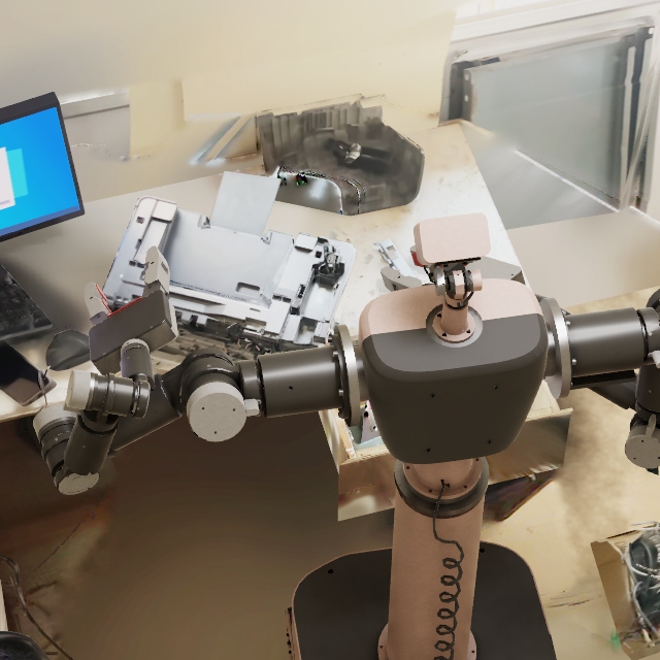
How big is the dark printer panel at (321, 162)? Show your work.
Actual size ≈ 30.9 cm
Opposite edges: (265, 170), (423, 148)
Size in the image = √((423 - 265)² + (170 - 148)²) = 160 px
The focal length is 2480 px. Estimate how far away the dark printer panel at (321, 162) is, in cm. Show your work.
Distance = focal length · actual size / size in the image = 2480 · 30.9 / 160 = 478.9 cm
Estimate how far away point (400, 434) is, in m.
4.041
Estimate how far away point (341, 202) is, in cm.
477.4
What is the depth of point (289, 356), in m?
3.995
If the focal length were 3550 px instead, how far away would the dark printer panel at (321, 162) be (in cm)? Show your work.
Distance = focal length · actual size / size in the image = 3550 · 30.9 / 160 = 685.6 cm
